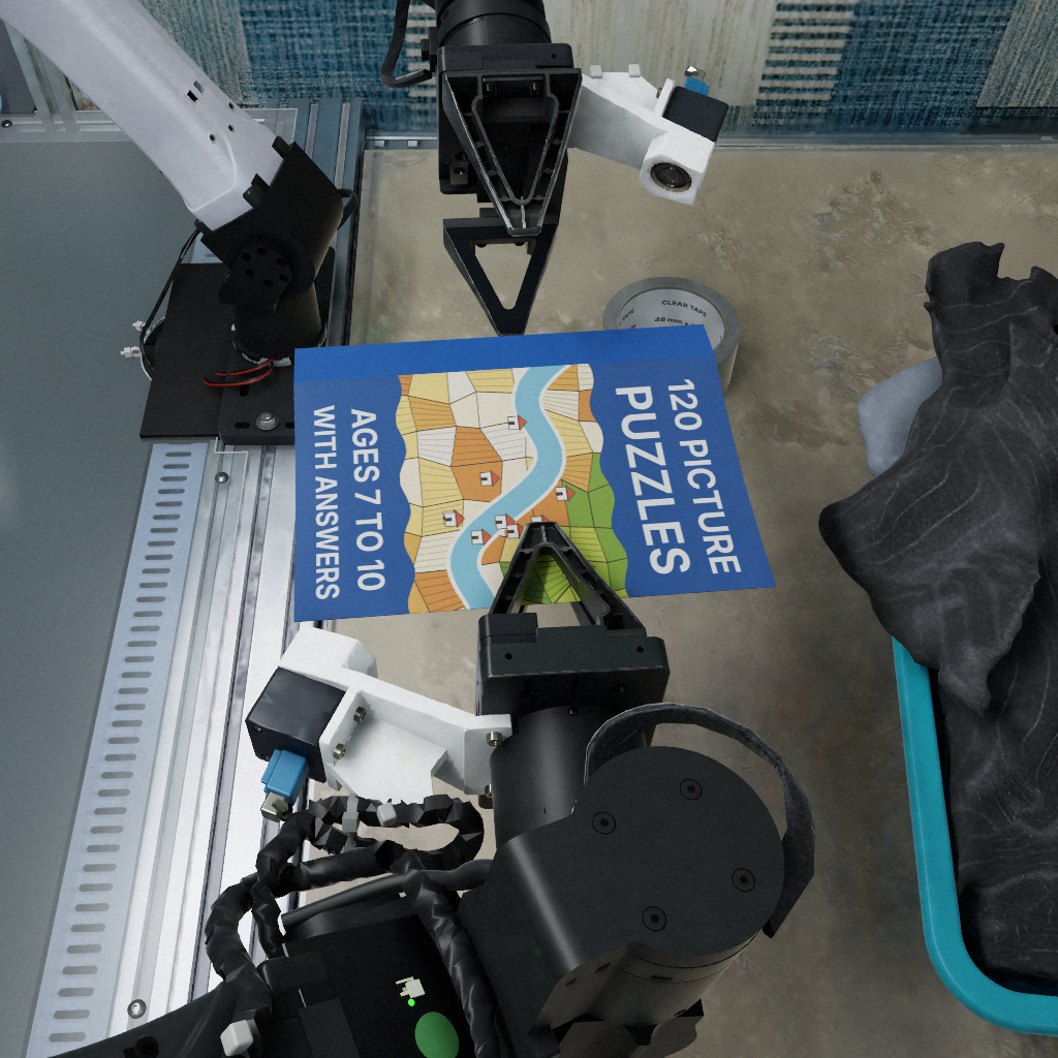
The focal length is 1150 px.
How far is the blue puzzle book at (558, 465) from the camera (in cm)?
50.5
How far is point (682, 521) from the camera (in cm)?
48.8
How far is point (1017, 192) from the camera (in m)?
0.986
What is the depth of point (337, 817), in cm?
39.4
